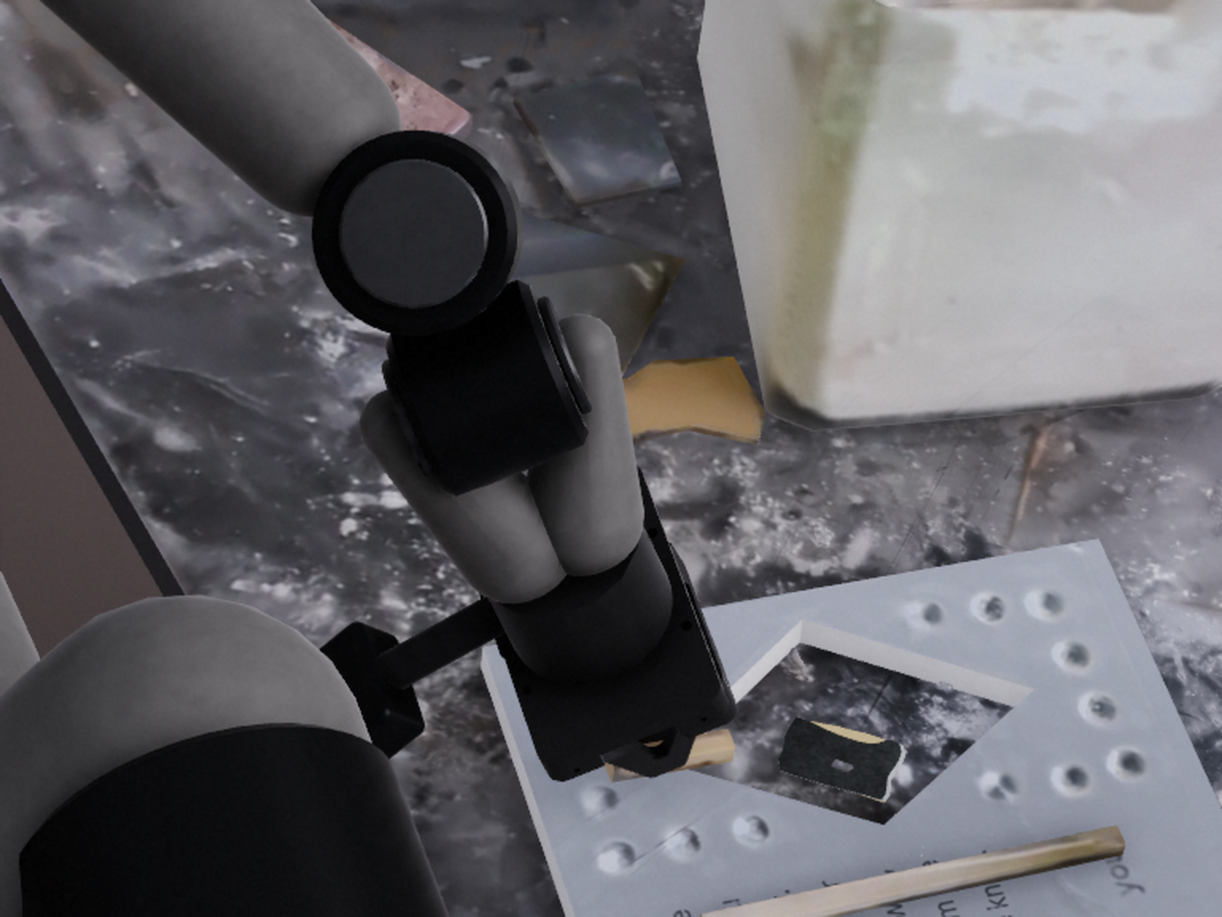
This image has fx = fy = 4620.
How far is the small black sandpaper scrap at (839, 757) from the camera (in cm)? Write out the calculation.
Actual size ≈ 4.2 cm
Edges: (784, 741), (894, 773)
Size in pixels = sqrt((894 - 784)^2 + (773 - 741)^2) = 115 px
Distance from the camera = focal length * actual size / size in pixels = 4620 * 4.2 / 115 = 168.7 cm
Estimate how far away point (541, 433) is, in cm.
146.5
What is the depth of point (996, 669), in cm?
170.0
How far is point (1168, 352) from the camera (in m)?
1.780
